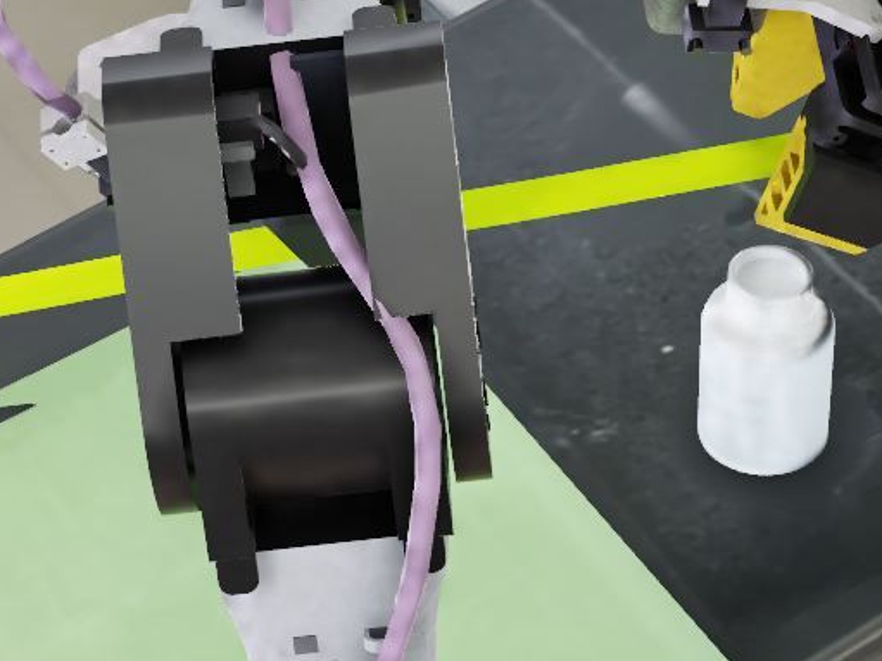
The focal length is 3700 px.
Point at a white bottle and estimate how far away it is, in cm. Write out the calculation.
Pixel: (751, 399)
Edge pixels: (762, 474), (771, 245)
Apparent size = sqrt((771 - 762)**2 + (474 - 245)**2) = 229 px
Physical size ~ 9.3 cm
Depth = focal length * physical size / apparent size = 3700 * 9.3 / 229 = 150.3 cm
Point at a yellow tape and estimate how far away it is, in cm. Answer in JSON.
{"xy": [573, 197], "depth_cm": 136.6}
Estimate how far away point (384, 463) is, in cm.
98.1
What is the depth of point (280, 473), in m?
0.981
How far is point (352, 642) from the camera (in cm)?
100.3
